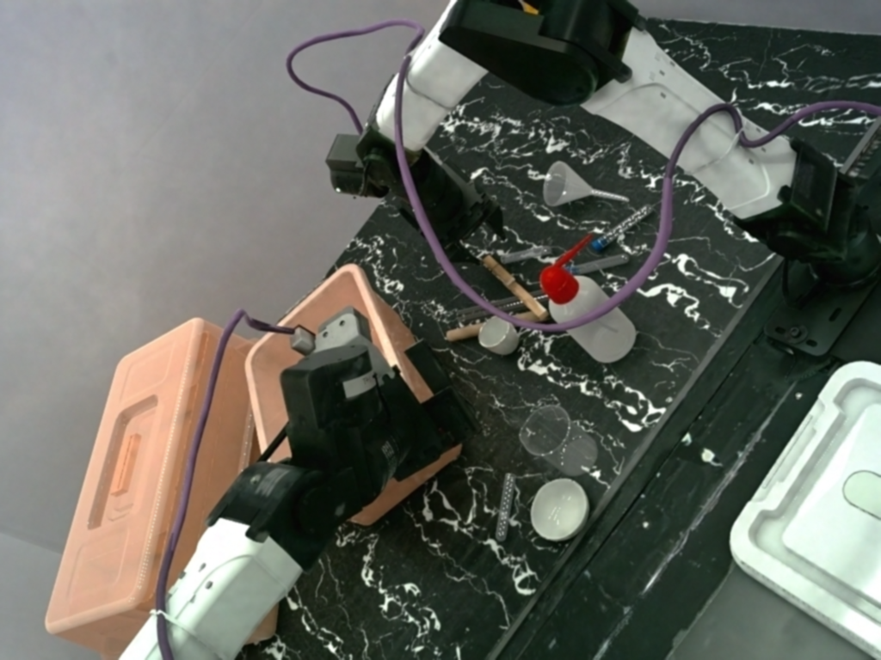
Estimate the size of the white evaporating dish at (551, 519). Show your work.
Real span ≈ 6.7 cm
Opposite edges: (560, 478), (560, 540)
Apparent span = 540 - 478 = 62 px
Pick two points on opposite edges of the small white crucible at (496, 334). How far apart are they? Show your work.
Real span ≈ 5.2 cm
Opposite edges: (481, 327), (517, 344)
Apparent span = sqrt((517 - 481)^2 + (344 - 327)^2) = 40 px
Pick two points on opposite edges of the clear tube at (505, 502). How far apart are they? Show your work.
Real span ≈ 7.7 cm
Opposite edges: (499, 541), (511, 473)
Apparent span = sqrt((511 - 499)^2 + (541 - 473)^2) = 69 px
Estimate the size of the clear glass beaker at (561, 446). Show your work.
Real span ≈ 8.6 cm
Opposite edges: (530, 415), (587, 471)
Apparent span = sqrt((587 - 530)^2 + (471 - 415)^2) = 80 px
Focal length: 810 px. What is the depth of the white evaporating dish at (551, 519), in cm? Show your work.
Distance = focal length * real span / apparent span = 810 * 6.7 / 62 = 87.5 cm
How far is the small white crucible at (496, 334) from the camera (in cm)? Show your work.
Distance = focal length * real span / apparent span = 810 * 5.2 / 40 = 105.3 cm
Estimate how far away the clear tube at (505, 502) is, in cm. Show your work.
Distance = focal length * real span / apparent span = 810 * 7.7 / 69 = 90.4 cm
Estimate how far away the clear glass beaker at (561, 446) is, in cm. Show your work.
Distance = focal length * real span / apparent span = 810 * 8.6 / 80 = 87.1 cm
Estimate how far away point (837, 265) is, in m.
0.747
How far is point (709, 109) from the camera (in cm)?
66.0
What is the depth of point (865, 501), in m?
0.673
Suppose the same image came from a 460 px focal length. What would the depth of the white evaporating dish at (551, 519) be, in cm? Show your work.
Distance = focal length * real span / apparent span = 460 * 6.7 / 62 = 49.7 cm
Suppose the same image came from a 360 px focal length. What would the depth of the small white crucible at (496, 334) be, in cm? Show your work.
Distance = focal length * real span / apparent span = 360 * 5.2 / 40 = 46.8 cm
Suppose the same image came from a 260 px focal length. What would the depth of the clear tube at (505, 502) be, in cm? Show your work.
Distance = focal length * real span / apparent span = 260 * 7.7 / 69 = 29.0 cm
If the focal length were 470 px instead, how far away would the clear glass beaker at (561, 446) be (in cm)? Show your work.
Distance = focal length * real span / apparent span = 470 * 8.6 / 80 = 50.5 cm
